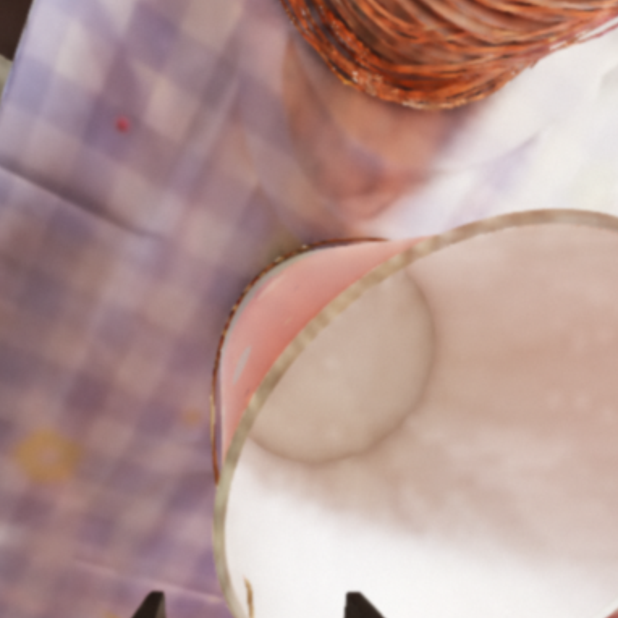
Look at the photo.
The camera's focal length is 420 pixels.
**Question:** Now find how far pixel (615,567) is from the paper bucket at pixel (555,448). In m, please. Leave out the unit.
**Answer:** 0.047

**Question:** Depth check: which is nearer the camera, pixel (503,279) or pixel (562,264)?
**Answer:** pixel (562,264)

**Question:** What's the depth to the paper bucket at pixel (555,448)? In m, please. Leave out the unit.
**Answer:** 0.202

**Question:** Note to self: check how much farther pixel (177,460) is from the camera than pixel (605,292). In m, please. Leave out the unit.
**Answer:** 0.074

